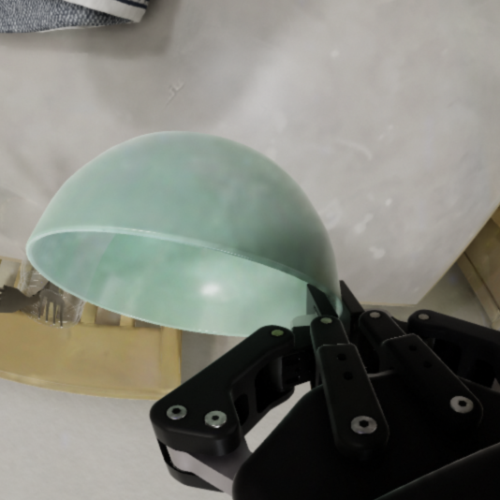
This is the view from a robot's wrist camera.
Input: In the picture from the camera on the wrist, what's the up/down difference between the utensil and the gripper's direction line?
Output: down: 40mm
Input: Checking alignment with the fork: does the arm go left or right?
Output: left
Input: How far does the hand have to reach forward to get level with the utensil?
Output: roughly 77mm
Input: what sideways move puts the gripper in line with the utensil?
Output: left: 240mm
Input: How far must I push the gripper forward so the fingertips line up with the fork?
Output: roughly 74mm
